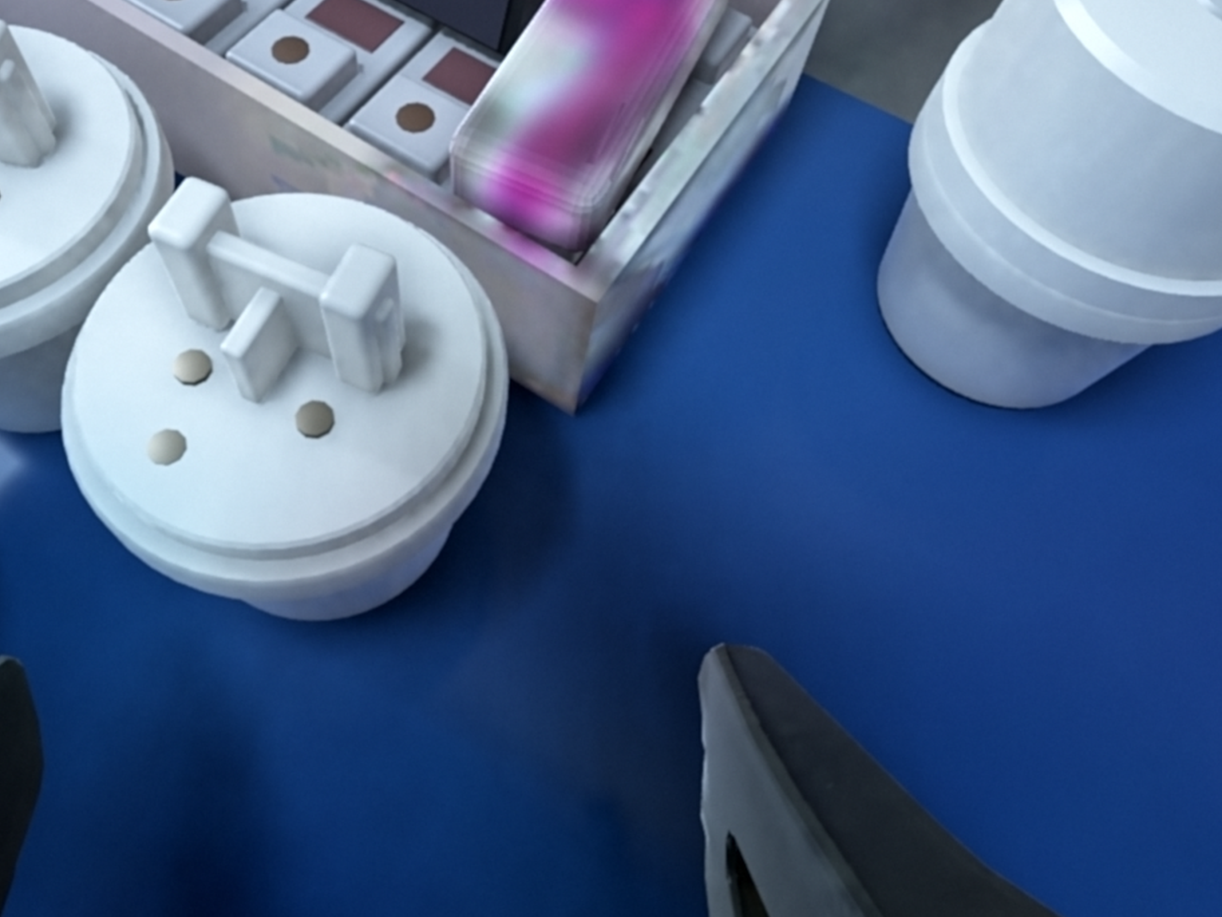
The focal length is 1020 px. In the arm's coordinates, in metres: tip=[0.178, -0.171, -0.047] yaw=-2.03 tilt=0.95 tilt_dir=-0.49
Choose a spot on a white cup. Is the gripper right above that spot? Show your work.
White cup: pixel (1189, 151)
Going straight down, the gripper lands at: (398, 772)
Gap right in the image: about 0.083 m
Gap up in the image: about 0.052 m
Image right, in the arm's axes = (cos(yaw), sin(yaw)) = (cos(-2.03), sin(-2.03)) = (-0.443, -0.896)
Image up, in the arm's axes = (-sin(yaw), cos(yaw)) = (0.896, -0.443)
Move = gap right * image right + gap up * image up = 0.083 * (-0.443, -0.896) + 0.052 * (0.896, -0.443) = (0.010, -0.097) m
Target = tip + move = (0.178, -0.171) + (0.010, -0.097) = (0.188, -0.268) m
Distance to move = sqrt(0.010^2 + (-0.097)^2) = 0.098 m
Lined up (within 0.02 m)? 0.098 >= 0.02, so no
